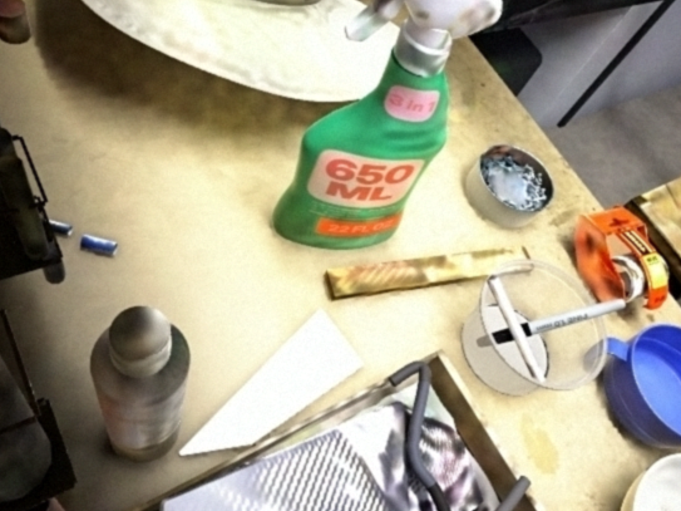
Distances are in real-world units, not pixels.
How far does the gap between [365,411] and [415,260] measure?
0.513 feet

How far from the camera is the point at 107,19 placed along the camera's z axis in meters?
0.446

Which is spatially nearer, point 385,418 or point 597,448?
point 385,418

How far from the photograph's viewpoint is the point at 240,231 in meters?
0.503

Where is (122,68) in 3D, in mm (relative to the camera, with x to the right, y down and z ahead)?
(-213, -183, 558)

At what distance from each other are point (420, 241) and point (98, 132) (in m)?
0.314

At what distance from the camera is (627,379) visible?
0.490 metres

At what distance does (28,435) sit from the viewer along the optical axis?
0.685ft

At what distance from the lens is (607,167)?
211.7 centimetres

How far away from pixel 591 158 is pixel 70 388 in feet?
6.879

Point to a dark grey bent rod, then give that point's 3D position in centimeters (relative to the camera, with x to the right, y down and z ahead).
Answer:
(427,476), at (5.7, 14.7, 37.7)

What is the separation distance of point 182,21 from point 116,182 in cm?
14.6

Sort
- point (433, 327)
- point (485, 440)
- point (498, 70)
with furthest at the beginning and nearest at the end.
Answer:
point (498, 70) > point (433, 327) > point (485, 440)

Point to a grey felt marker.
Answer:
(568, 318)

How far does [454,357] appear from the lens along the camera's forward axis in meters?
0.499

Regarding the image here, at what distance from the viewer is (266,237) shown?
1.663 feet

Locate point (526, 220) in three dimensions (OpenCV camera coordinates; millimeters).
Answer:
(190, -36, 585)

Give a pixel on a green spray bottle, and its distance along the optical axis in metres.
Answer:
(351, 193), 0.453 metres

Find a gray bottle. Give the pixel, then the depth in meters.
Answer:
[156,423], 0.309 meters

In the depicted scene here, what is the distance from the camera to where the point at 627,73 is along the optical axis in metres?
2.074

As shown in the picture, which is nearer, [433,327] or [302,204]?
[302,204]

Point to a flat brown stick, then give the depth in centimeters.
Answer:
(371, 283), 50.0 centimeters
